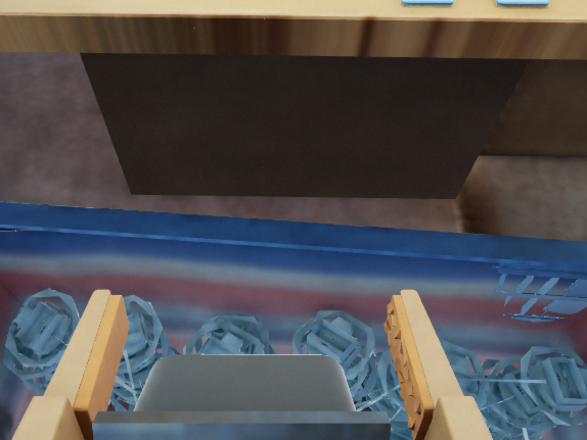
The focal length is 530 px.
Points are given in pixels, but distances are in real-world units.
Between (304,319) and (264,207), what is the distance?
412 millimetres

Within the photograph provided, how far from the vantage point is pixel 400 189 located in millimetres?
1121

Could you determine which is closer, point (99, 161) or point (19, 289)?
point (19, 289)

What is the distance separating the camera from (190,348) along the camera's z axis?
0.643 m

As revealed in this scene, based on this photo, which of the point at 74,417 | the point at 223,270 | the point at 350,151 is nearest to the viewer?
the point at 74,417

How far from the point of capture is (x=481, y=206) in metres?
1.145

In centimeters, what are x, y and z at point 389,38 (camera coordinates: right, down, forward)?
(4.6, -8.8, 26.7)

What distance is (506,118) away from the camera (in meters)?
1.127

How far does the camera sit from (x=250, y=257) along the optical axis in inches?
24.15

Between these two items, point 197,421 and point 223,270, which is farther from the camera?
point 223,270

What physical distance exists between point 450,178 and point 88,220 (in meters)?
0.754

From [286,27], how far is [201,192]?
880mm

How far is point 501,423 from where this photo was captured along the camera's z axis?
0.737 m

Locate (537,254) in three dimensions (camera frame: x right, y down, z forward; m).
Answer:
(0.255, 0.038, 0.572)

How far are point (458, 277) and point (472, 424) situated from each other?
1.824ft

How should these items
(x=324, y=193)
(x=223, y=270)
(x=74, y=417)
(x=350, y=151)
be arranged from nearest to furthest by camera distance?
1. (x=74, y=417)
2. (x=223, y=270)
3. (x=350, y=151)
4. (x=324, y=193)

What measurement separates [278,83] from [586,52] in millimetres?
637

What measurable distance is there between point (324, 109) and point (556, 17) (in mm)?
675

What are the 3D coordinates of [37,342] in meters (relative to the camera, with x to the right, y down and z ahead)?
(-0.316, 0.152, 0.628)

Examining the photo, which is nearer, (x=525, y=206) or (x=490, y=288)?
(x=490, y=288)

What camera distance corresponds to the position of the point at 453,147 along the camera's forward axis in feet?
3.330

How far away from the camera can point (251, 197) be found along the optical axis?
3.712 ft

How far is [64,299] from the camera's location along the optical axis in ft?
2.183
